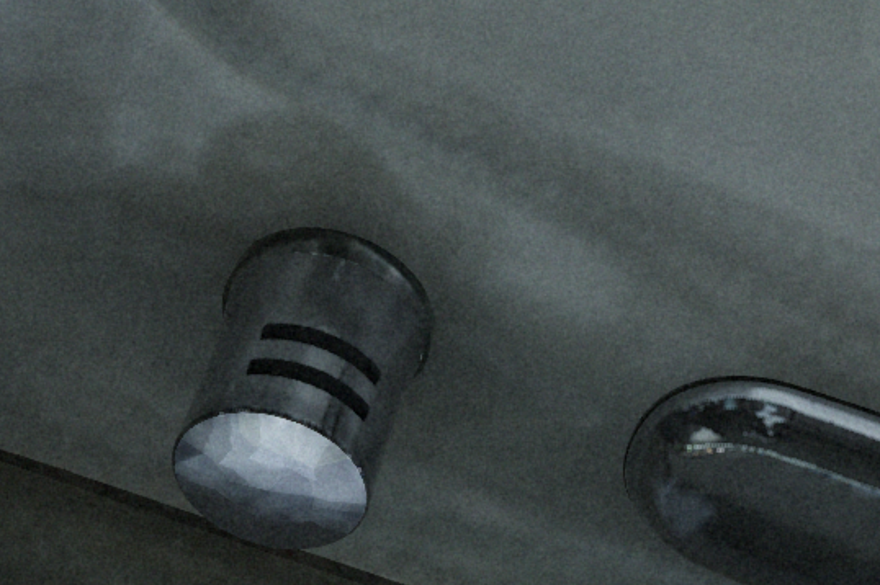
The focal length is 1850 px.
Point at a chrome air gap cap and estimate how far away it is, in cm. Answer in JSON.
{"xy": [319, 378], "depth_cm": 36.5}
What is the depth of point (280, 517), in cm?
37.7
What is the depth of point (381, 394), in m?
0.38
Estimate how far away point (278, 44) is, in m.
0.37
